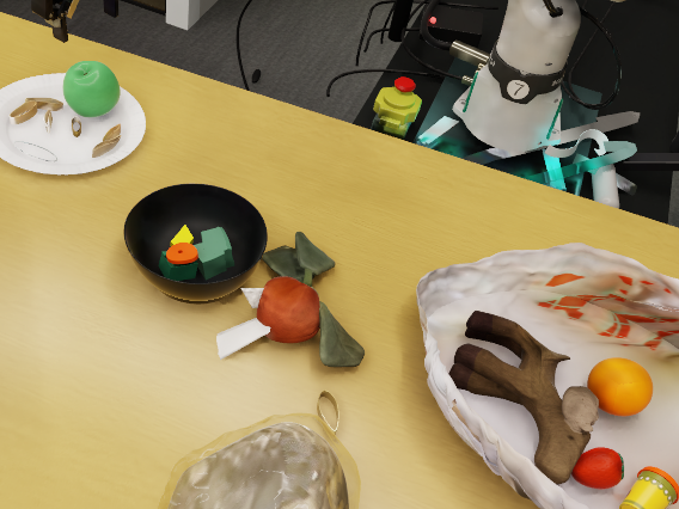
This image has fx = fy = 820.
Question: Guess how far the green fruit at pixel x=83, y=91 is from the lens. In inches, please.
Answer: 44.9 inches

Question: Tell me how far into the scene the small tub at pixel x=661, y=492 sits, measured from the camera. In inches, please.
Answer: 33.9 inches

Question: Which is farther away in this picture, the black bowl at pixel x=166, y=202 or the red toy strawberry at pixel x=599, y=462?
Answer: the black bowl

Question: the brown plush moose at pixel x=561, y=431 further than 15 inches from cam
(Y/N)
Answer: Y

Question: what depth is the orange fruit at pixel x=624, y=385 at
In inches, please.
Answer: 36.5 inches

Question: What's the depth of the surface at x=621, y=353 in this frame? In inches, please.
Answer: 41.0 inches

